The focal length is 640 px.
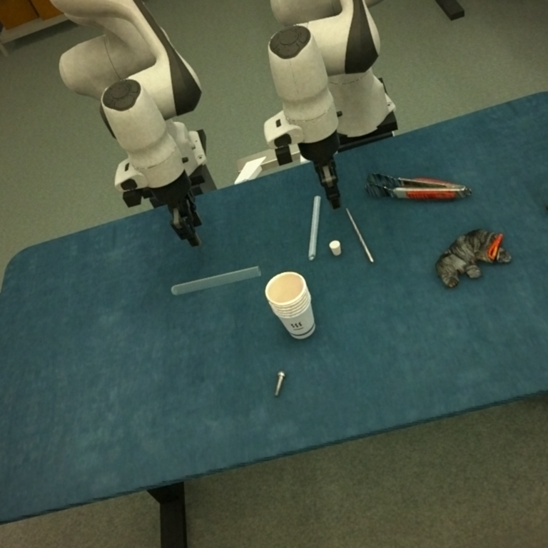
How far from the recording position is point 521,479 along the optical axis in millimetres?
1674

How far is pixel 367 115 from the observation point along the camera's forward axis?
153.5cm

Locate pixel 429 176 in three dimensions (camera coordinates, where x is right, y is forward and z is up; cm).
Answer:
(34.4, 142.7, 21.6)

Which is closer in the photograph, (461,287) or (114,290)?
(461,287)

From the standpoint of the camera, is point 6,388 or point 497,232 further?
point 6,388

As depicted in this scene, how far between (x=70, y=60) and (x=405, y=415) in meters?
1.03

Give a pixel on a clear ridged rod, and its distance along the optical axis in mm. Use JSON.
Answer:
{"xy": [316, 221], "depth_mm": 1416}

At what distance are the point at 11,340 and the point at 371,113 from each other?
0.99 m

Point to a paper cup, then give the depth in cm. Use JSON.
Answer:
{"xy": [291, 284], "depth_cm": 120.3}

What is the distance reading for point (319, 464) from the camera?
1.86 metres

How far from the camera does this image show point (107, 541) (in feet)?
6.20

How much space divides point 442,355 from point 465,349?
0.133ft

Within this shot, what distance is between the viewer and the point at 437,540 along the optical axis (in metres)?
1.63

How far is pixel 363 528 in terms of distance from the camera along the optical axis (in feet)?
5.60

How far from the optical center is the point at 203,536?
181.7cm

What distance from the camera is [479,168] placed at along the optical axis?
139.8cm

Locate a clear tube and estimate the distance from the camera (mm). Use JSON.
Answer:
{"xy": [255, 270], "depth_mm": 1361}

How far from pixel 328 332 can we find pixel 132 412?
0.41m

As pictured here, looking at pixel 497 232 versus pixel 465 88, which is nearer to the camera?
pixel 497 232

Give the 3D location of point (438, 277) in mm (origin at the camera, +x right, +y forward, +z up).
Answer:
(316, 1237, -8)
